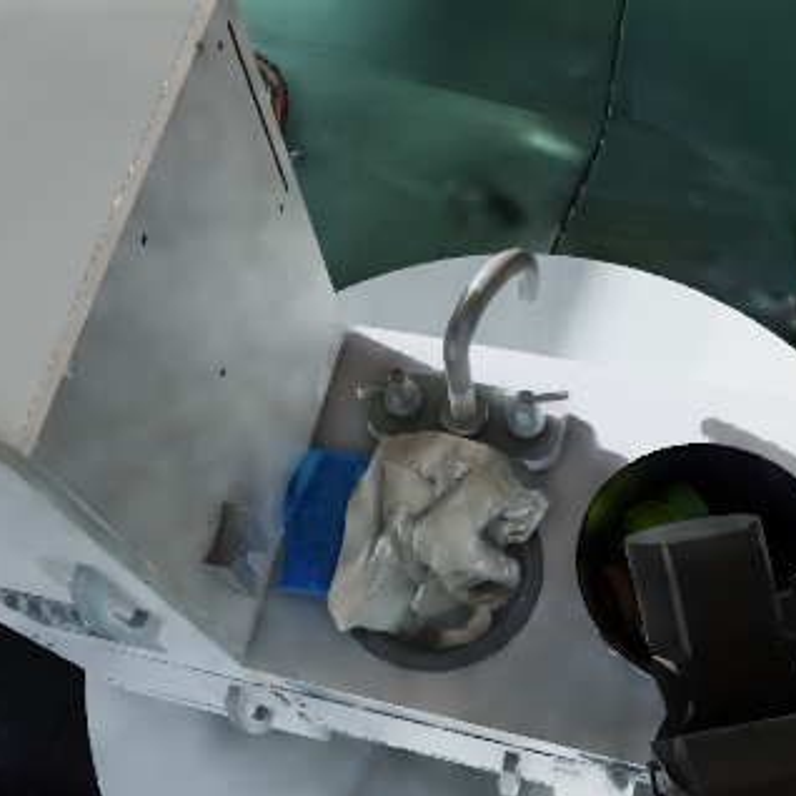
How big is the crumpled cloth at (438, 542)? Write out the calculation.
True size ≈ 16.1 cm
Opposite edges: (410, 643), (467, 440)
Apparent size = √((467 - 410)² + (643 - 440)²) = 211 px
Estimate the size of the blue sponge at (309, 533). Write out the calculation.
True size ≈ 11.7 cm
Opposite edges: (292, 592), (335, 451)
Apparent size = √((335 - 292)² + (592 - 451)²) = 147 px
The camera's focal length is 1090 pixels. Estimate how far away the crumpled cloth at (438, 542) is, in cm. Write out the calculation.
Depth = focal length · true size / apparent size = 1090 · 16.1 / 211 = 83.2 cm
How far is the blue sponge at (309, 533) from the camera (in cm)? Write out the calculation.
Depth = focal length · true size / apparent size = 1090 · 11.7 / 147 = 86.8 cm
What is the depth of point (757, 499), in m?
0.77
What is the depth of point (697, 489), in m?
0.78
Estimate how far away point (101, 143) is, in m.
0.55
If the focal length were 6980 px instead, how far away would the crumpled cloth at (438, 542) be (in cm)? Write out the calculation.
Depth = focal length · true size / apparent size = 6980 · 16.1 / 211 = 532.6 cm
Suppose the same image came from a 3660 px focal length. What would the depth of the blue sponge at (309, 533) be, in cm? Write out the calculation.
Depth = focal length · true size / apparent size = 3660 · 11.7 / 147 = 291.3 cm
